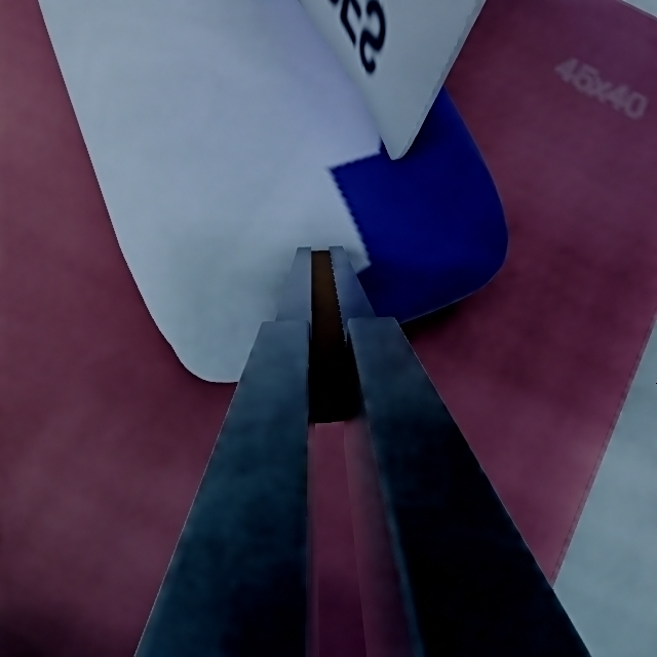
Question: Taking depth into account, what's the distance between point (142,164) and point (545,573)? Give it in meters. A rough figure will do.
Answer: 0.20 m.

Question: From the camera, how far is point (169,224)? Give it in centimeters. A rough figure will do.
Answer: 8 cm.

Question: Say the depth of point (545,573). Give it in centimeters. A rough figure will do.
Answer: 11 cm.

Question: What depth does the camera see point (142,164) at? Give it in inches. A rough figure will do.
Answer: 3 in.

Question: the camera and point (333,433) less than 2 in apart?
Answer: Nope.

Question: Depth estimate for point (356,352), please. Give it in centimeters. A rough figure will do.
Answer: 3 cm.

